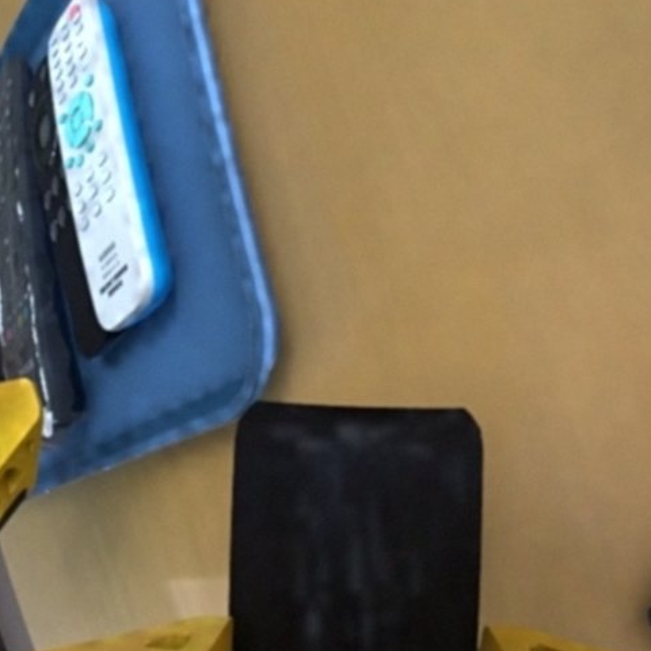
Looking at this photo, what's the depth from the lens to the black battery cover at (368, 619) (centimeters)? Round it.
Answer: 9
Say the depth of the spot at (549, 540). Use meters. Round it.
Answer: 0.15
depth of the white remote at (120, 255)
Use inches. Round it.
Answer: 9
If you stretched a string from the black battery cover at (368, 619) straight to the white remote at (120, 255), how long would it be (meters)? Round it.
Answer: 0.18
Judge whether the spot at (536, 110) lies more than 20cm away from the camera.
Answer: No
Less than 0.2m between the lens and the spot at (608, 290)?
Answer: Yes
